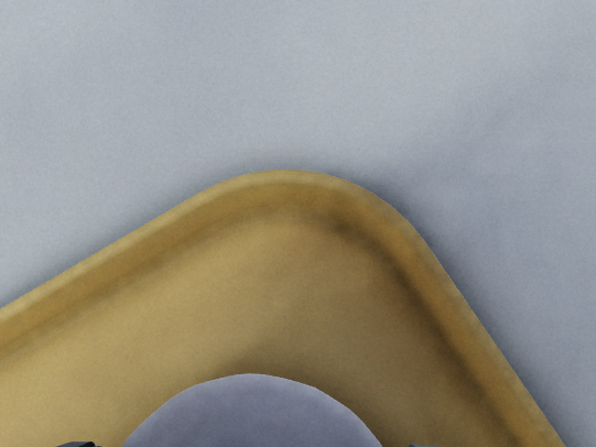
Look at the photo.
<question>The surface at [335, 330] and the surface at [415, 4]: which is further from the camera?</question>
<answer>the surface at [415, 4]</answer>
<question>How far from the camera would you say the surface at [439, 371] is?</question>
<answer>0.148 m</answer>
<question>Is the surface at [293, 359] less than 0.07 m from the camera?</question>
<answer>no</answer>
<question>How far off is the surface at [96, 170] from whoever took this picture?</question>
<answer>0.166 m</answer>
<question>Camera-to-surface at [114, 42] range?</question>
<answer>0.176 m</answer>
